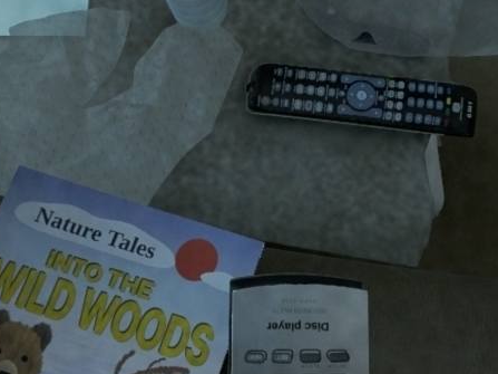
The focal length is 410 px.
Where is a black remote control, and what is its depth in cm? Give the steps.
Pixel: (308, 101)
Edges: (246, 85), (476, 112)
Span in pixels = sqrt((476 - 246)**2 + (112 - 85)**2) = 232 px
Real span ~ 20.7 cm
Distance = focal length * real span / span in pixels = 410 * 20.7 / 232 = 36.6 cm
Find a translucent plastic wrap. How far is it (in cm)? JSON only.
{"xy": [148, 128], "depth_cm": 38.0}
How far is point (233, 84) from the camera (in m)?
0.393
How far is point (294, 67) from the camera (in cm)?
36.7
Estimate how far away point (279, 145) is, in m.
0.386
